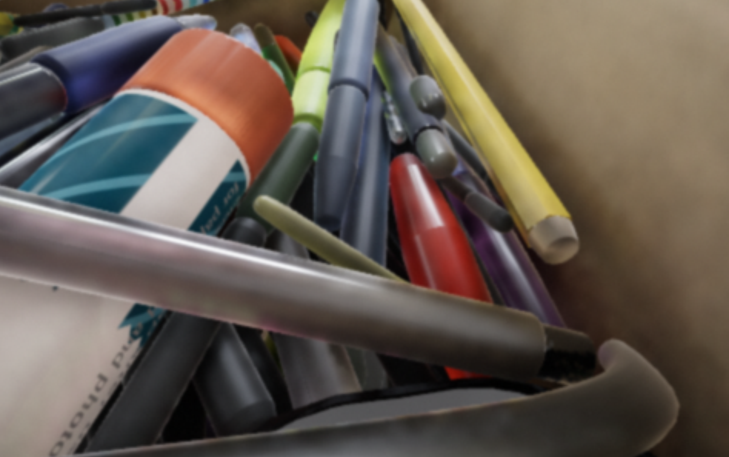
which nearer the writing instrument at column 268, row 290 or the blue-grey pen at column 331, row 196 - The writing instrument
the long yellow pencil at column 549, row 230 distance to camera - 7 centimeters
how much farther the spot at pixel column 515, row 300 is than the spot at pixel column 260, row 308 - 3 centimeters
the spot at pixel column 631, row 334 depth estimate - 8 centimeters
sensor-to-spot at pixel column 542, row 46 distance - 11 centimeters
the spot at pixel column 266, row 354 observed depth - 9 centimeters
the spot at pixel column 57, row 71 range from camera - 8 centimeters
